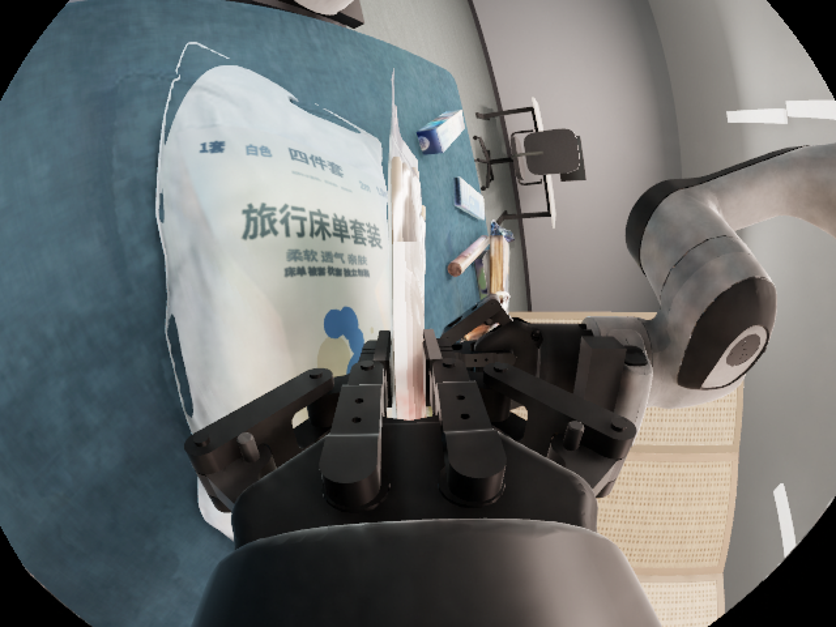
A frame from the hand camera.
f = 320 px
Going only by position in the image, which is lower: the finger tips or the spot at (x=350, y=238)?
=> The finger tips.
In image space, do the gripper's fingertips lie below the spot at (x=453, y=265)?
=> Yes.
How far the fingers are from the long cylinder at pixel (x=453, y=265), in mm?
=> About 358 mm.
